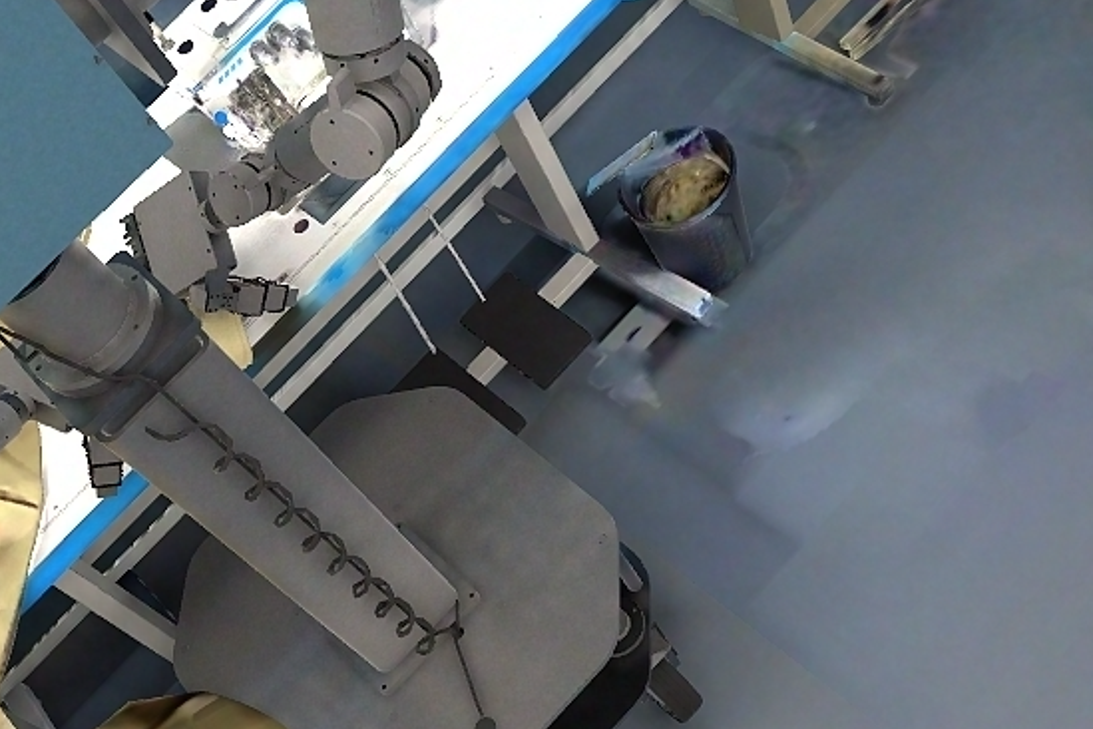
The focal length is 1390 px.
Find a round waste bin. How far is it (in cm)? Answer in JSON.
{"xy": [709, 247], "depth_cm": 230.3}
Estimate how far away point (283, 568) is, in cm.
154.1
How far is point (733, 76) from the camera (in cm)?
265.0
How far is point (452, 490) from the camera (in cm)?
189.7
